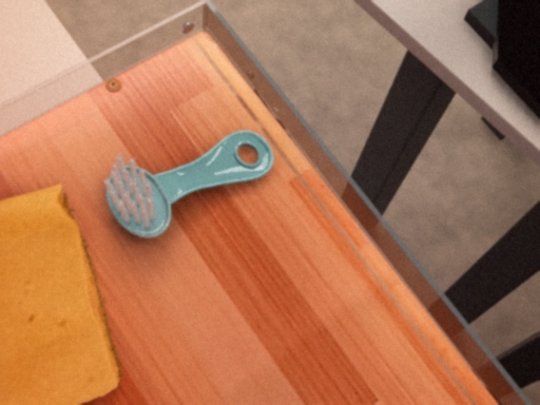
**Question:** For my depth test, please say which of the spot at pixel <417, 17> and the spot at pixel <68, 239> is the farther object.
**Answer:** The spot at pixel <417, 17>.

**Question:** Tell me which of the spot at pixel <436, 1> and the spot at pixel <57, 190> is more distant from the lens.
**Answer:** The spot at pixel <436, 1>.

**Question:** How far away does the teal brush at <138, 212> sit from the point where this was shot?
**Answer:** ~399 mm.

**Question:** Quick one: depth of the spot at pixel <94, 299>?
**Answer:** ~390 mm.

